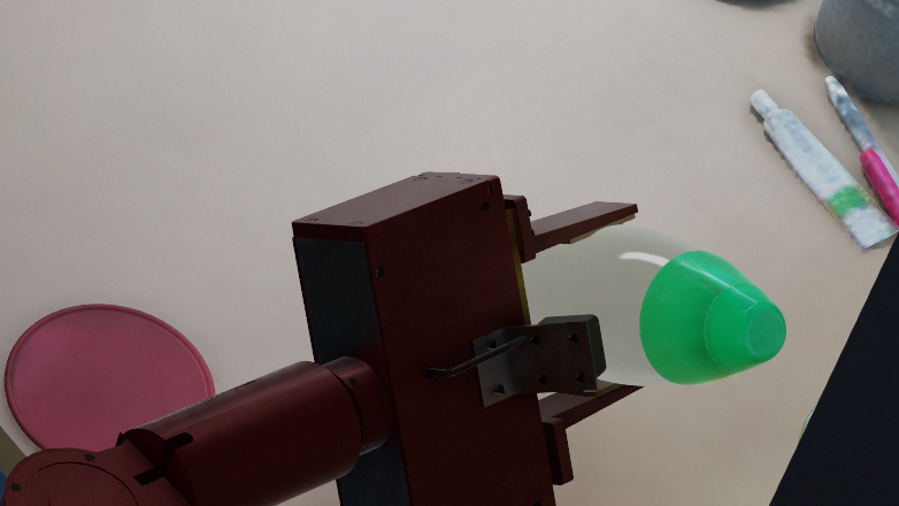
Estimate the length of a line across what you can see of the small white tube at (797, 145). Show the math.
True span ≈ 9.5 cm
Endpoints: (752, 94), (881, 241)
Span in pixels = √((881 − 752)² + (241 − 94)²) = 196 px
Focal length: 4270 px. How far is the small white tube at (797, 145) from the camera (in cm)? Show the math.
Depth = focal length × true span ÷ span in pixels = 4270 × 9.5 ÷ 196 = 207.0 cm
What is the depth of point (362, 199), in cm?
164.8
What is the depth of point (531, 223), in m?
1.703
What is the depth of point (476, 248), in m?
1.642
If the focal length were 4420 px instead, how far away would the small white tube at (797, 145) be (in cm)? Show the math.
Depth = focal length × true span ÷ span in pixels = 4420 × 9.5 ÷ 196 = 214.2 cm
